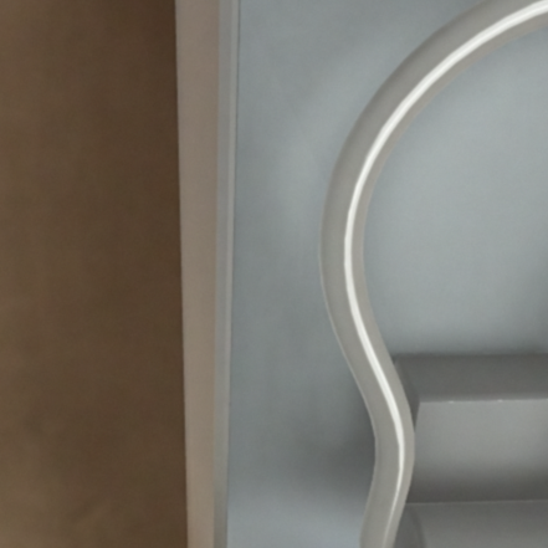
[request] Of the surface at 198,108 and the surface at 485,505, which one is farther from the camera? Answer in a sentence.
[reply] Comparing how far the surface at 485,505 and the surface at 198,108 are from the camera, the farther is the surface at 485,505.
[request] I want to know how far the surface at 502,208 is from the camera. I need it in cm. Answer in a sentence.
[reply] The camera depth at the surface at 502,208 is 12.6 cm.
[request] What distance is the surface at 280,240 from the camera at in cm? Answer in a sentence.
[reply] The distance between the camera and the surface at 280,240 comes out to 12.4 cm.
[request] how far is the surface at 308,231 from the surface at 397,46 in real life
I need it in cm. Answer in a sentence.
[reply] Going straight from the surface at 397,46 to the surface at 308,231 covers 2.9 cm.
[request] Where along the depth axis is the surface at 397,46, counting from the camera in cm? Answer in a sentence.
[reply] The surface at 397,46 appears at a camera distance of 11.4 cm.
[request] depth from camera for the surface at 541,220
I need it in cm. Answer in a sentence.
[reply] From where the picture was taken, the surface at 541,220 is about 12.8 cm away.
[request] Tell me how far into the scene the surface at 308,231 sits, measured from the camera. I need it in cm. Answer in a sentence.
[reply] The surface at 308,231 is at a depth of 12.4 cm.
